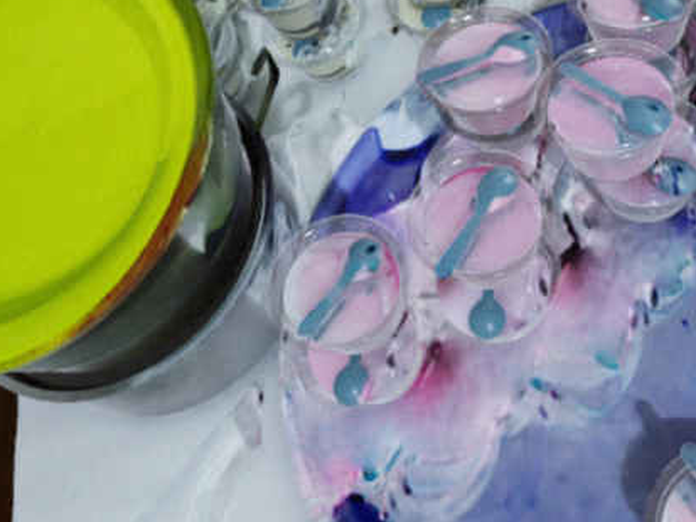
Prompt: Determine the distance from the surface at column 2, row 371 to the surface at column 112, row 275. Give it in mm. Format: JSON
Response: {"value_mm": 68}

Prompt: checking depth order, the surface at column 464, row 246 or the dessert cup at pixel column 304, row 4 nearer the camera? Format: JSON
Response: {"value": "surface at column 464, row 246"}

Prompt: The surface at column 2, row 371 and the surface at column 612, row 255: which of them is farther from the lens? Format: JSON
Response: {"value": "surface at column 612, row 255"}

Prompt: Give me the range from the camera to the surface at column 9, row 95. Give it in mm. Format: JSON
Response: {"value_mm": 441}

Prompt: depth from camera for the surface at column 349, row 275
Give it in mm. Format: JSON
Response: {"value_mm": 429}

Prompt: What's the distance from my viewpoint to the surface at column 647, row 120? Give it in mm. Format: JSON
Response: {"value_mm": 390}

